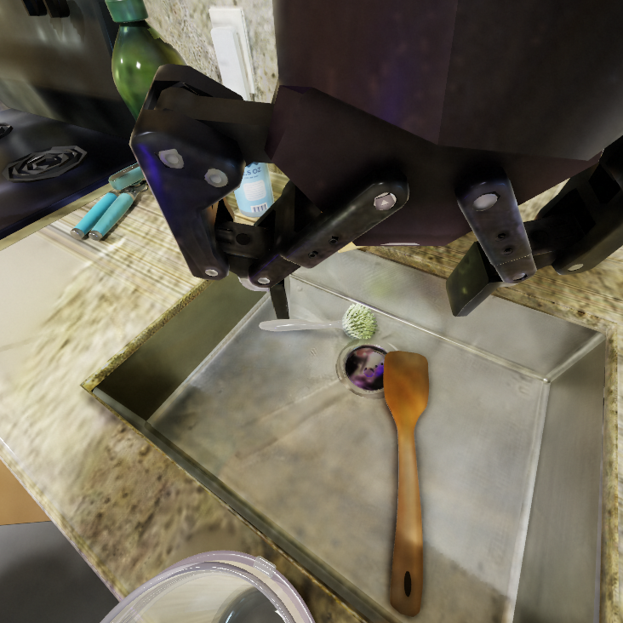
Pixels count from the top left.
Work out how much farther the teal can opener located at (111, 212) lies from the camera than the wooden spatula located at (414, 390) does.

73 millimeters.

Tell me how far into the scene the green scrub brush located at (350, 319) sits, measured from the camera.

544 millimeters.

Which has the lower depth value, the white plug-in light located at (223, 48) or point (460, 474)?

Point (460, 474).

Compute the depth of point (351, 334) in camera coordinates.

550 millimeters.

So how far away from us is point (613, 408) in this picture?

306 millimeters.

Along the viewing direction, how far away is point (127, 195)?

586 millimeters.

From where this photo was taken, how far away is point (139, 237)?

535 millimeters.

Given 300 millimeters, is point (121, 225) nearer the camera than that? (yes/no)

No.

